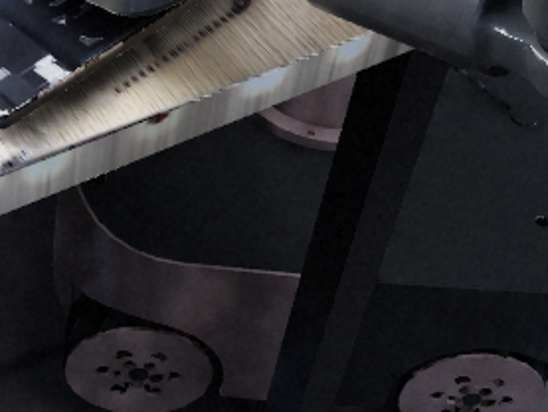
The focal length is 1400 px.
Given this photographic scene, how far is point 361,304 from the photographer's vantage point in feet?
3.642

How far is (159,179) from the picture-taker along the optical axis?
1245 mm

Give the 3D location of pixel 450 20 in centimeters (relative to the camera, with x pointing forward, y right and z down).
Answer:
(46.2, 5.8, -6.1)

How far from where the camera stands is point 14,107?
0.566 metres

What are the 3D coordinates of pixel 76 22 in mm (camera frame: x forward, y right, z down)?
(605, -86, -80)

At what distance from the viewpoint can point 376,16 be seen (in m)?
0.486

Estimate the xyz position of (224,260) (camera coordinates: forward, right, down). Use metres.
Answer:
(1.197, -0.042, 0.046)

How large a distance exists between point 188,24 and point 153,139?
0.063m

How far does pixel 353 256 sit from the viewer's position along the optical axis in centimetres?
104.2

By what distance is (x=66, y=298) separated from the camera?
134.8 centimetres

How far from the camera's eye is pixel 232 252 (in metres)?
1.204

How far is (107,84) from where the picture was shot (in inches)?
23.79

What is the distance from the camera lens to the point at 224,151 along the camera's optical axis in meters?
1.280
